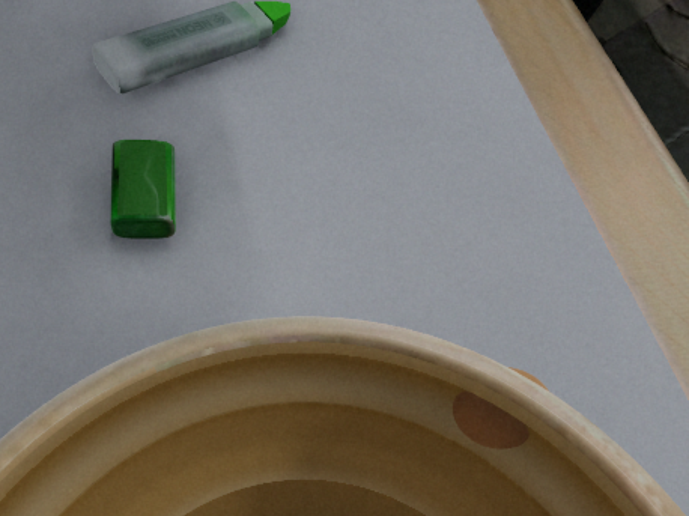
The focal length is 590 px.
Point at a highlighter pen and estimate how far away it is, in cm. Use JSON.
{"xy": [157, 53], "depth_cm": 25.6}
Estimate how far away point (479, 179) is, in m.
0.28
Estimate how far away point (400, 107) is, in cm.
29.0
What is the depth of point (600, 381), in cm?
23.6
